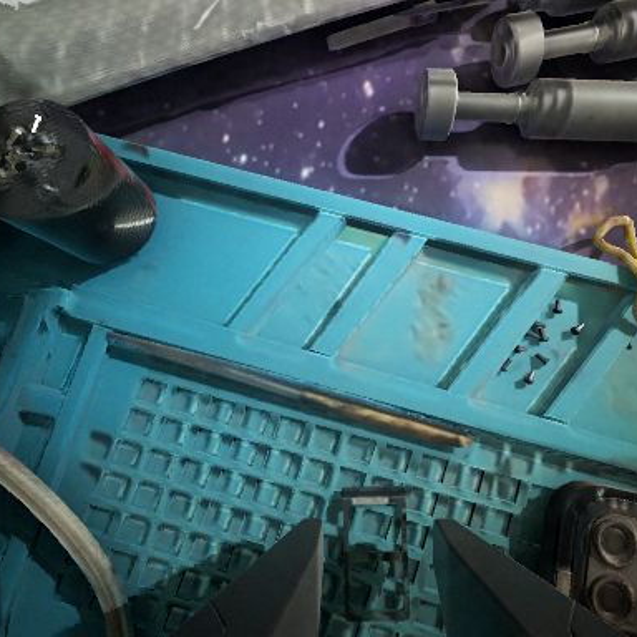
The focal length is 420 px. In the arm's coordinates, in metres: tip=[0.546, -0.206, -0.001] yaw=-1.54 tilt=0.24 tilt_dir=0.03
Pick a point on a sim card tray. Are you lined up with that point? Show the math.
Sim card tray: pixel (374, 495)
Where the gripper would land: (374, 524)
Error right in the image ≈ -0.001 m
Error up in the image ≈ 0.008 m
Image right, in the arm's axes = (cos(yaw), sin(yaw)) = (cos(-1.54), sin(-1.54)) = (0.031, -1.000)
Image up, in the arm's axes = (-sin(yaw), cos(yaw)) = (1.000, 0.031)
Move = error right * image right + error up * image up = -0.001 * (0.031, -1.000) + 0.008 * (1.000, 0.031) = (0.008, 0.001) m
Goal = tip + move = (0.546, -0.206) + (0.008, 0.001) = (0.554, -0.205) m
Distance to move = sqrt(0.008^2 + 0.001^2) = 0.008 m
Lined up (within 0.02 m)? 0.008 < 0.02, so yes
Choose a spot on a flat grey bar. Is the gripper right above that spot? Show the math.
Flat grey bar: pixel (347, 40)
Where the gripper would land: (374, 524)
Error right in the image ≈ -0.007 m
Error up in the image ≈ 0.135 m
Image right, in the arm's axes = (cos(yaw), sin(yaw)) = (cos(-1.54), sin(-1.54)) = (0.031, -1.000)
Image up, in the arm's axes = (-sin(yaw), cos(yaw)) = (1.000, 0.031)
Move = error right * image right + error up * image up = -0.007 * (0.031, -1.000) + 0.135 * (1.000, 0.031) = (0.135, 0.011) m
Goal = tip + move = (0.546, -0.206) + (0.135, 0.011) = (0.681, -0.195) m
Distance to move = sqrt(0.135^2 + 0.011^2) = 0.135 m
Lined up (within 0.02 m)? 0.135 >= 0.02, so no
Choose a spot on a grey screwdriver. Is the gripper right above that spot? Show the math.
Grey screwdriver: pixel (636, 25)
Where the gripper would land: (374, 524)
Error right in the image ≈ 0.071 m
Error up in the image ≈ 0.129 m
Image right, in the arm's axes = (cos(yaw), sin(yaw)) = (cos(-1.54), sin(-1.54)) = (0.031, -1.000)
Image up, in the arm's axes = (-sin(yaw), cos(yaw)) = (1.000, 0.031)
Move = error right * image right + error up * image up = 0.071 * (0.031, -1.000) + 0.129 * (1.000, 0.031) = (0.131, -0.067) m
Goal = tip + move = (0.546, -0.206) + (0.131, -0.067) = (0.677, -0.273) m
Distance to move = sqrt(0.131^2 + (-0.067)^2) = 0.147 m
Lined up (within 0.02 m)? 0.147 >= 0.02, so no
